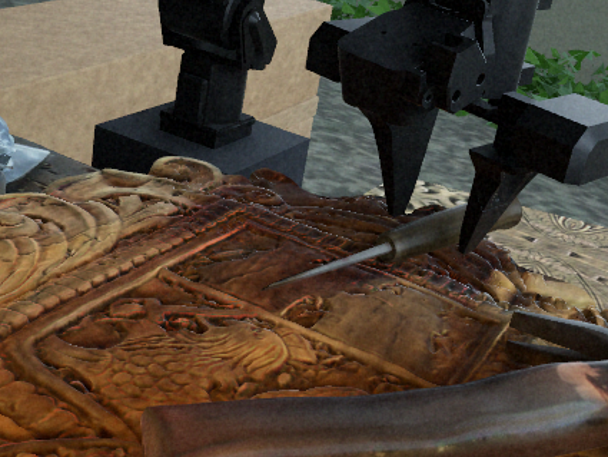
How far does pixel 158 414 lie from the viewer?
1.089ft

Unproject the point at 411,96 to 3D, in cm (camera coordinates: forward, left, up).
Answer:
(45.0, -4.9, 6.1)

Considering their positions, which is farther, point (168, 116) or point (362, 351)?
point (168, 116)

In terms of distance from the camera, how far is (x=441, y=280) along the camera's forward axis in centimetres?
53.7

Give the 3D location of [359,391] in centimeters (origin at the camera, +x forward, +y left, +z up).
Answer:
(42.4, -2.4, -7.0)

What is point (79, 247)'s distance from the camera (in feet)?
1.642

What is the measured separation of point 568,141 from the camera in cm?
45.4

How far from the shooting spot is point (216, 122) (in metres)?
0.859

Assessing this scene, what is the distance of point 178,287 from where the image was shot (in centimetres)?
48.1

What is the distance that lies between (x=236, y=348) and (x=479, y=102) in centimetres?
18.4

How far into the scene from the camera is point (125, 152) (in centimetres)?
85.2

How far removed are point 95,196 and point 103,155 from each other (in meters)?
0.306

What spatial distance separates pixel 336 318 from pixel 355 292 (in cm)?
3.4

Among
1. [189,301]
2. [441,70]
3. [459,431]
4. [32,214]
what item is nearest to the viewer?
[459,431]

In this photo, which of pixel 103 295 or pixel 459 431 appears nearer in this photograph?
pixel 459 431

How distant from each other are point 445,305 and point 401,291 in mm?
24

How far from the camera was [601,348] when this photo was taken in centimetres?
45.5
